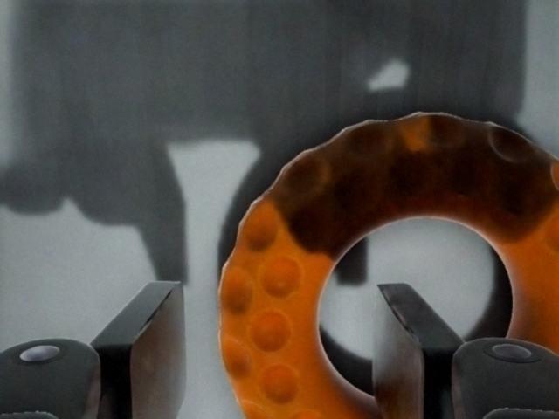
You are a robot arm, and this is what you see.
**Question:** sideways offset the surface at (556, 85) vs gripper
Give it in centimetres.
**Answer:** Close to 6.4 cm right.

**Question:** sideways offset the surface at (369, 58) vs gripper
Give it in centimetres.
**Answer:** Close to 2.1 cm right.

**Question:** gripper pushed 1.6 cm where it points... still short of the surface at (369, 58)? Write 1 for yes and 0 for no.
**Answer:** 1

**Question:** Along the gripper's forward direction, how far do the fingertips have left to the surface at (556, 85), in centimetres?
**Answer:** Looks like 2.8 cm.

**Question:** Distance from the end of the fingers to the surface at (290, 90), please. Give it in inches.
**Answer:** Approximately 2.2 in.

